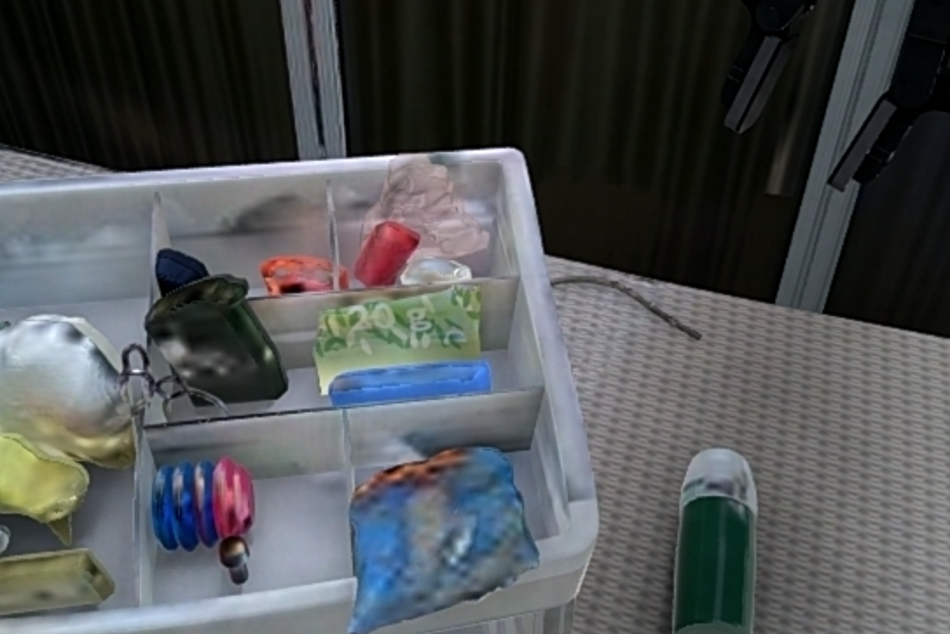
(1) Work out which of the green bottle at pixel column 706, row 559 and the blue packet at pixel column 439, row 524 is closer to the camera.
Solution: Of the two, the green bottle at pixel column 706, row 559 and the blue packet at pixel column 439, row 524, the one nearest the camera is the blue packet.
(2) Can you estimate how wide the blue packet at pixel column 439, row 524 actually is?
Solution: The blue packet at pixel column 439, row 524 is roughly 1.9 inches across.
